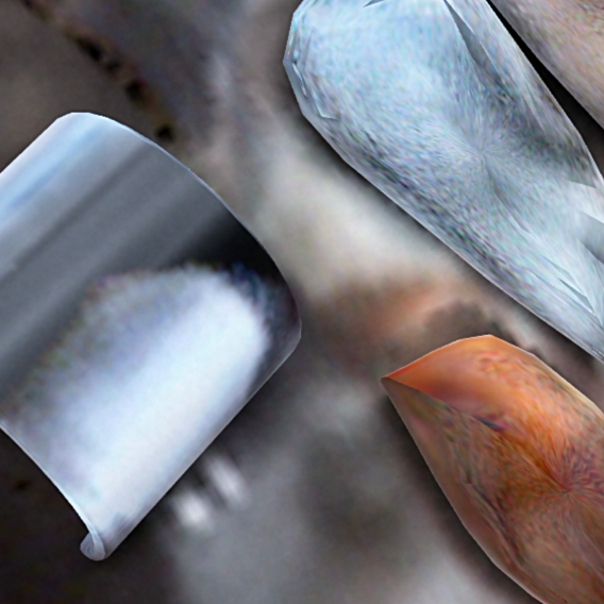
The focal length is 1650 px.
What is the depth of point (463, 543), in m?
0.258
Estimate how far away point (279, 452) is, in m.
0.253
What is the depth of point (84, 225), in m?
0.225
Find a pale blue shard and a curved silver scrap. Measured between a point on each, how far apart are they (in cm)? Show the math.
Pale blue shard: at (447, 99), depth ~ 27.8 cm
Curved silver scrap: at (2, 307), depth ~ 21.9 cm
Gap across the image ~ 7.4 cm
Depth gap = 27.8 - 21.9 = 5.9 cm
Straight-line distance = sqrt(gap across the image**2 + depth gap**2) = sqrt(7.4**2 + 5.9**2) = 9.5 cm
